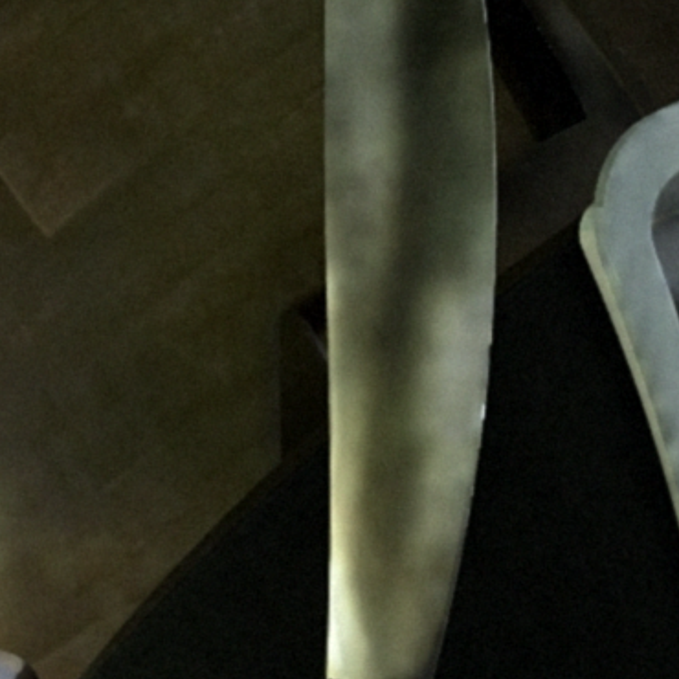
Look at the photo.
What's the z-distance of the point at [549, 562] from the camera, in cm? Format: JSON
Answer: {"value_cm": 15.4}
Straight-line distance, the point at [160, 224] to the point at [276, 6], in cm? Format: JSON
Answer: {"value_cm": 32.0}
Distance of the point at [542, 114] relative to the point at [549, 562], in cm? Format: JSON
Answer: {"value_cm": 80.5}
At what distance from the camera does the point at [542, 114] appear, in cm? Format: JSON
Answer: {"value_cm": 85.0}
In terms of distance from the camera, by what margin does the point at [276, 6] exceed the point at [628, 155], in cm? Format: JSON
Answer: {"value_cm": 72.6}
